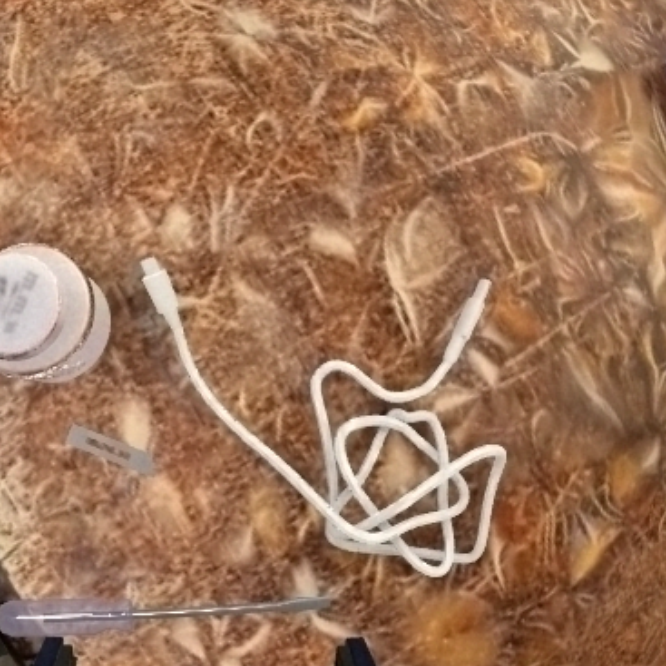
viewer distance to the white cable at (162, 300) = 252 millimeters
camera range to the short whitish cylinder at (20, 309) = 206 millimeters
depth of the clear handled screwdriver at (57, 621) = 227 millimeters
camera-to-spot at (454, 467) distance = 240 millimeters
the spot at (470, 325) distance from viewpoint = 281 millimeters
